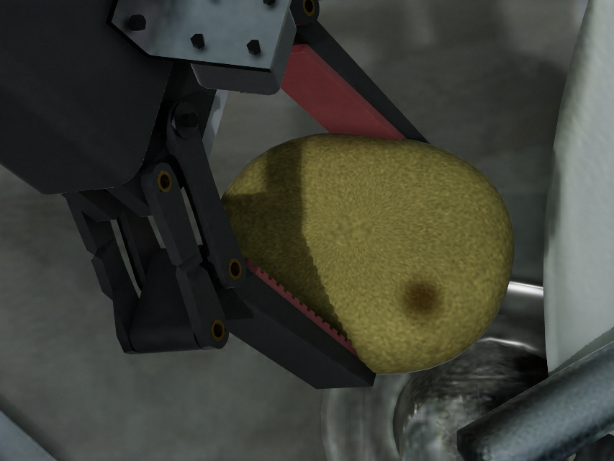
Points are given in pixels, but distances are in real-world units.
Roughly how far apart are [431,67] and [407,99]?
0.67 inches

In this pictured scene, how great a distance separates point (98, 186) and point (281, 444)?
0.688 feet

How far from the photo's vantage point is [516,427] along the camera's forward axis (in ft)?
2.64

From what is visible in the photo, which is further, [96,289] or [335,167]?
[96,289]

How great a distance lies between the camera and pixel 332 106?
31.09 inches

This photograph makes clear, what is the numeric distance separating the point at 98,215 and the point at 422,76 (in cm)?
26.7

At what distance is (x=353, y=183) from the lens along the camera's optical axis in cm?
78.8

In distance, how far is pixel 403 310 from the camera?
770 millimetres

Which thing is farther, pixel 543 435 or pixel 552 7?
pixel 552 7

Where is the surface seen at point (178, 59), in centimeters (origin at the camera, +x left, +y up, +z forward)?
(3.5, 4.6, 68.2)

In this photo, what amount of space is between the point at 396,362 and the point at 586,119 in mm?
149

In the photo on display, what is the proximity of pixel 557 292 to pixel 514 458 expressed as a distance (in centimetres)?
7.2

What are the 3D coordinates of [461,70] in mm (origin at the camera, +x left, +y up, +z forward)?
(-59, 61, 953)

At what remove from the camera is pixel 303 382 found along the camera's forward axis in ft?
2.91

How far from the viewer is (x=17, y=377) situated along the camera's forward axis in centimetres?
89.2

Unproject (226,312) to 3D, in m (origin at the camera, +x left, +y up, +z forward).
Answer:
(0.024, -0.024, 0.743)

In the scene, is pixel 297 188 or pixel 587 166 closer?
pixel 297 188

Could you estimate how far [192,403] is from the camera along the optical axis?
0.88 meters

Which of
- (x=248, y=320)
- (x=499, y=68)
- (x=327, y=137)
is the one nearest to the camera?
(x=248, y=320)

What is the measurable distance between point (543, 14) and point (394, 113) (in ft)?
0.60

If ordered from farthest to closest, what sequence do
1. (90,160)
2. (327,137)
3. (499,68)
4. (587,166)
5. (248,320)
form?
(499,68), (587,166), (327,137), (248,320), (90,160)

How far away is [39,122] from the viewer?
66.1 centimetres

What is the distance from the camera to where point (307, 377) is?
78.2cm
